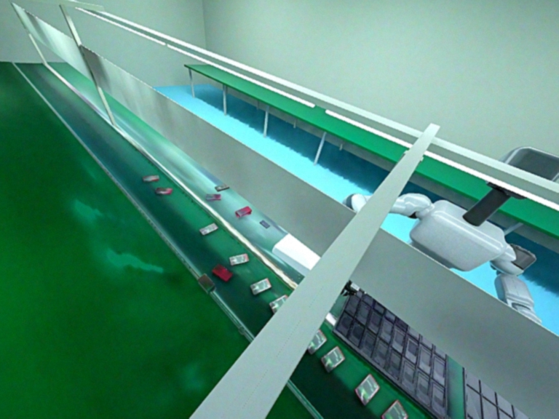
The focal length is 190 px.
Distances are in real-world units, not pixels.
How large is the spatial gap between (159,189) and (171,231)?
475 mm

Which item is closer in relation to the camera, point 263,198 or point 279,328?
point 279,328

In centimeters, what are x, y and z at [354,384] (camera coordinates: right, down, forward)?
(36.0, 83.7, 89.9)

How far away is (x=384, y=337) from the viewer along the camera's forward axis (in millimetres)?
1043

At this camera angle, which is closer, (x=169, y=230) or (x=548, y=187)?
(x=548, y=187)

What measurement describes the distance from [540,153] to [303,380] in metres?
1.28

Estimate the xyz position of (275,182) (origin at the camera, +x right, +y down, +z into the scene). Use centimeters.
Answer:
(-1.8, -12.2, 83.9)

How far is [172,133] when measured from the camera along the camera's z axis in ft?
4.20

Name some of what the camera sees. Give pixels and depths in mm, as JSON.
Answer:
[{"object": "black tray", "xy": [394, 380], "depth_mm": 914}, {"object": "green conveyor belt", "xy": [186, 214], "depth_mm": 1452}]

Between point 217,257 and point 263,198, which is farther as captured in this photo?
point 217,257

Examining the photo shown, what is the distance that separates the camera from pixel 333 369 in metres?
0.93

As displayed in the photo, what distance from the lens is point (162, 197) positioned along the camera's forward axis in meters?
1.53

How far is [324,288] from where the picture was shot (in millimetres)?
157

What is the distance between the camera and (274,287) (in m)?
1.16

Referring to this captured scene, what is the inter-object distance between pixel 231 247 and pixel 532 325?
128.0 centimetres

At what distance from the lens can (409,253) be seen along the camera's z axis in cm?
59.1

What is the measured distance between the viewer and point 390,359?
972mm

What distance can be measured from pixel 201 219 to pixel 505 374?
1608 millimetres
